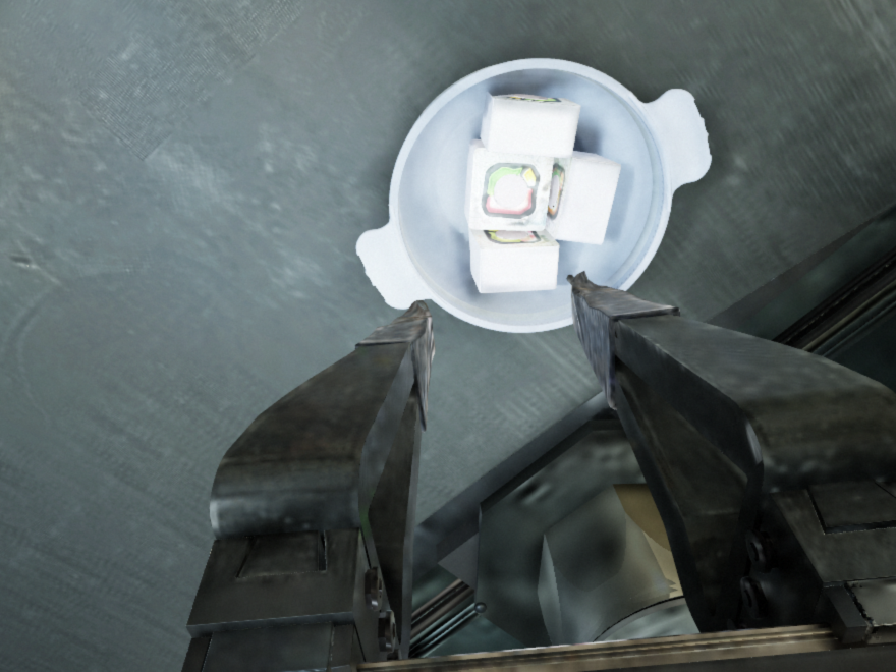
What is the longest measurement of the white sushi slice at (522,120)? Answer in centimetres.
4.3 centimetres.
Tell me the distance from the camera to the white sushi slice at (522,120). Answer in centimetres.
24.0 centimetres.
